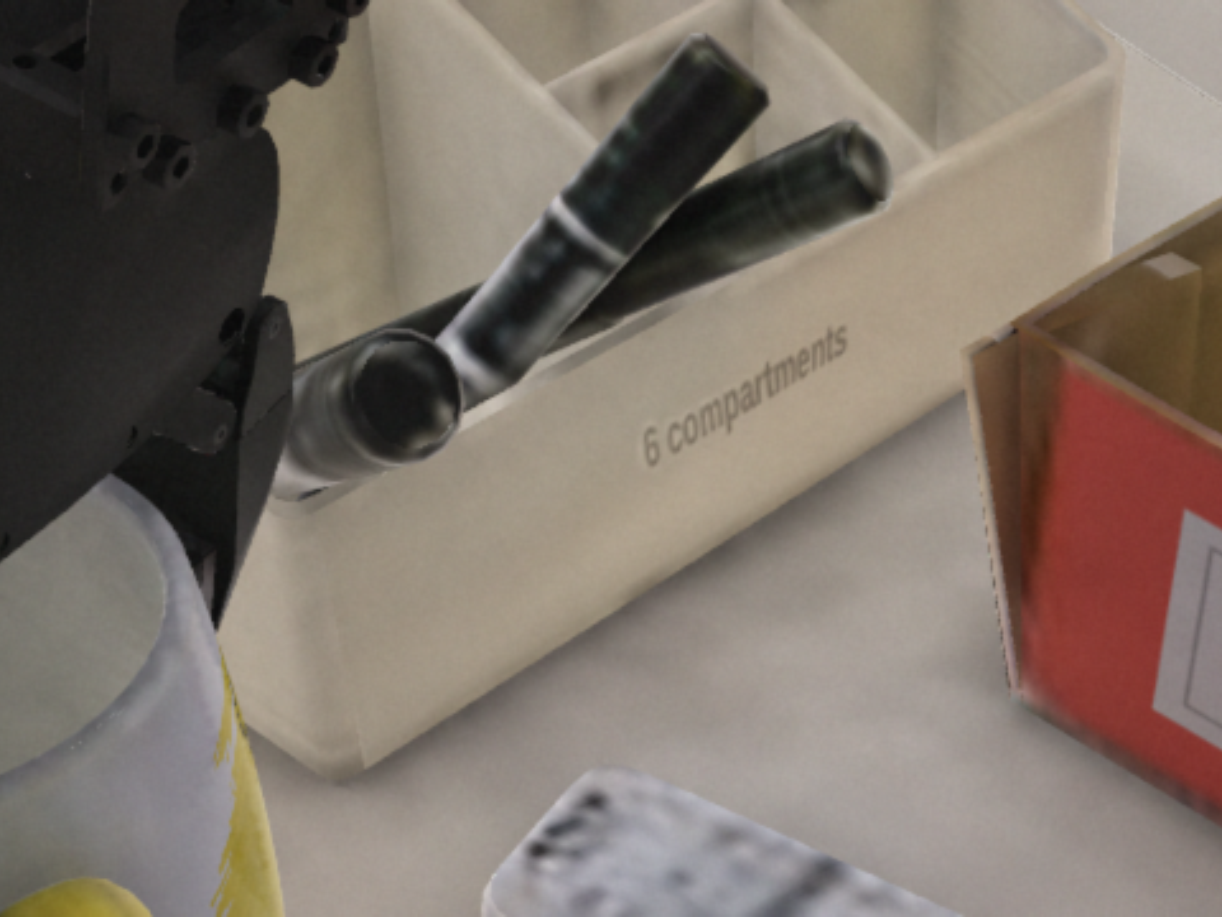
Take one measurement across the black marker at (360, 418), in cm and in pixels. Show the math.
Real span: about 2.1 cm
Opposite edges: (343, 349), (375, 473)
Span in pixels = sqrt((375 - 343)^2 + (473 - 349)^2) = 128 px
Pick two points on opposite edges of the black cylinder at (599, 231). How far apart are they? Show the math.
Real span: about 1.7 cm
Opposite edges: (556, 196), (629, 257)
Span in pixels = sqrt((629 - 556)^2 + (257 - 196)^2) = 95 px
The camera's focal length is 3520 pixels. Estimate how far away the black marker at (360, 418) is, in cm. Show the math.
Depth = focal length * real span / span in pixels = 3520 * 2.1 / 128 = 57.8 cm
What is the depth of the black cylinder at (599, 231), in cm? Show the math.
Depth = focal length * real span / span in pixels = 3520 * 1.7 / 95 = 63.0 cm
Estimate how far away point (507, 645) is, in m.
0.65
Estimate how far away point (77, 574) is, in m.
0.49
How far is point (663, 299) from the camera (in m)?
0.64
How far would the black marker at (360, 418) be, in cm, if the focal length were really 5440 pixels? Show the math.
Depth = focal length * real span / span in pixels = 5440 * 2.1 / 128 = 89.2 cm
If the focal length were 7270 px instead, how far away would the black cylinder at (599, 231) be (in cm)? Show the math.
Depth = focal length * real span / span in pixels = 7270 * 1.7 / 95 = 130.1 cm
